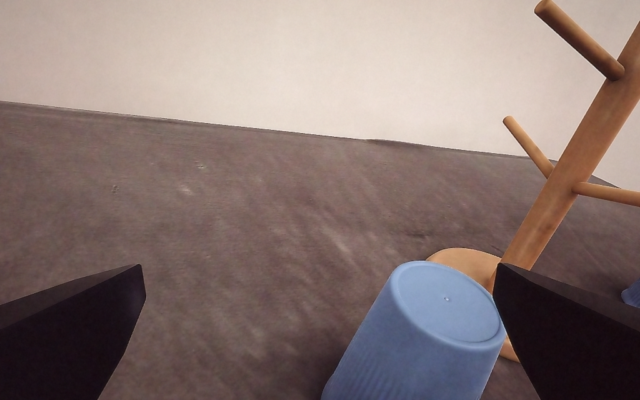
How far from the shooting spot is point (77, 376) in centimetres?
6.1

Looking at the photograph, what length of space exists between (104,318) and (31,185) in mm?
386

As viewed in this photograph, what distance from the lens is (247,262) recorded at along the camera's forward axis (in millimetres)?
311

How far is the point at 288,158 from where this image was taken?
1.821 ft

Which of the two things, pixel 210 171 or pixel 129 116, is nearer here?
pixel 210 171

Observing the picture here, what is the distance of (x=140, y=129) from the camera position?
0.54 metres

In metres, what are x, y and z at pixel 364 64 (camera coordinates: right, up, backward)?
(0.088, 0.270, -0.657)

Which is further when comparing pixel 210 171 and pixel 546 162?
pixel 210 171

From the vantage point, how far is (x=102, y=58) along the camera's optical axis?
0.54m

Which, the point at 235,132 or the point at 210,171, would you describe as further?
the point at 235,132

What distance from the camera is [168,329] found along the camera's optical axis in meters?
0.23

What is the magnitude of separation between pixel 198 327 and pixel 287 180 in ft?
0.89

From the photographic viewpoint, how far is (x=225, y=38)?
1.873 feet

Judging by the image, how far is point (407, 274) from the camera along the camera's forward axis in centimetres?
16.9

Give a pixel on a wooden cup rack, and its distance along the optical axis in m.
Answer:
[599,126], 0.241 m

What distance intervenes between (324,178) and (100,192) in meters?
0.29

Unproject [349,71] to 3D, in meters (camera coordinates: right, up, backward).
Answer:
(0.059, 0.255, -0.657)

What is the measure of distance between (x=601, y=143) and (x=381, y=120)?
0.51 meters
